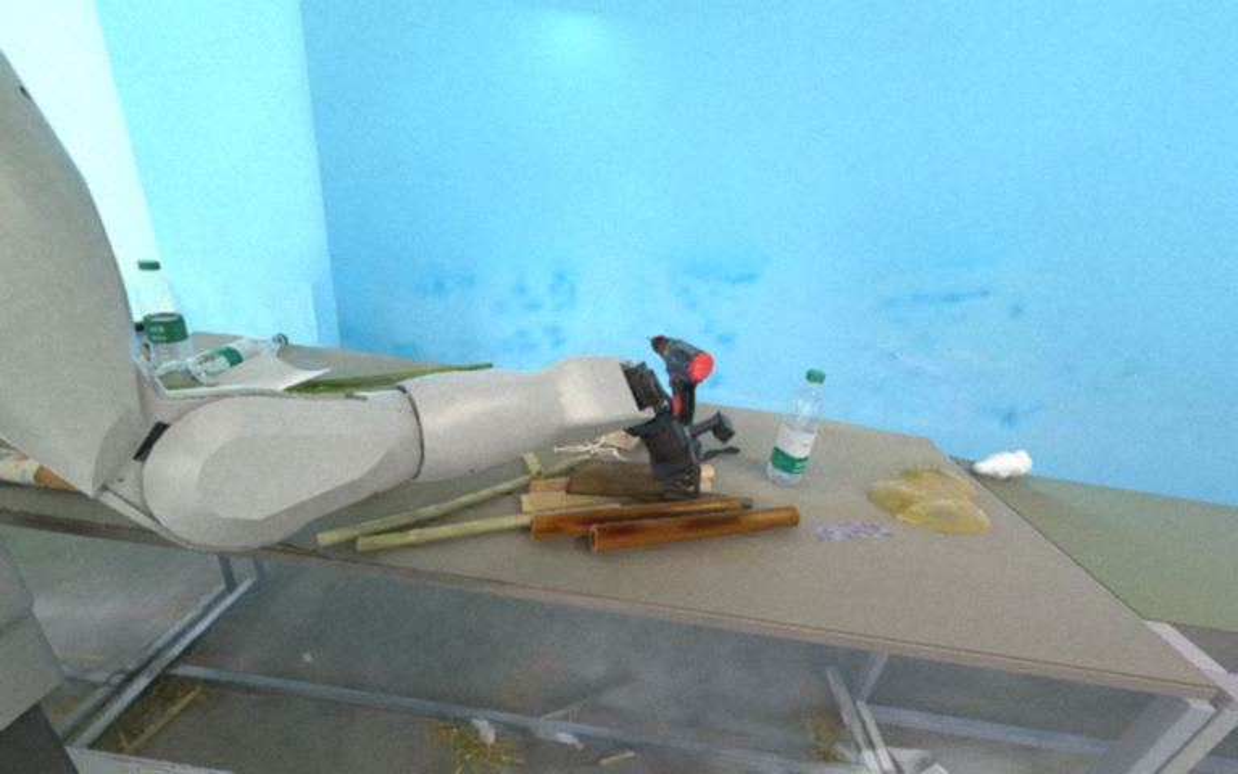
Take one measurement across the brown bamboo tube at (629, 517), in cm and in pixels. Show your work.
True size ≈ 33.1 cm
Endpoints: (530, 527), (741, 506)
Size in pixels = √((741 - 530)² + (527 - 506)²) = 212 px
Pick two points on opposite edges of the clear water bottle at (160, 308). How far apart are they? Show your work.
True size ≈ 19.9 cm
Endpoints: (151, 270), (175, 369)
Size in pixels = √((175 - 151)² + (369 - 270)²) = 102 px
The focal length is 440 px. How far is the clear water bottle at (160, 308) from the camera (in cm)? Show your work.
Distance = focal length × true size / size in pixels = 440 × 19.9 / 102 = 85.8 cm
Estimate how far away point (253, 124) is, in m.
1.411
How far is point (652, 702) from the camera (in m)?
1.235
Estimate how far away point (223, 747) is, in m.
1.018
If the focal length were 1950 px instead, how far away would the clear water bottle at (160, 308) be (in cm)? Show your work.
Distance = focal length × true size / size in pixels = 1950 × 19.9 / 102 = 380.4 cm
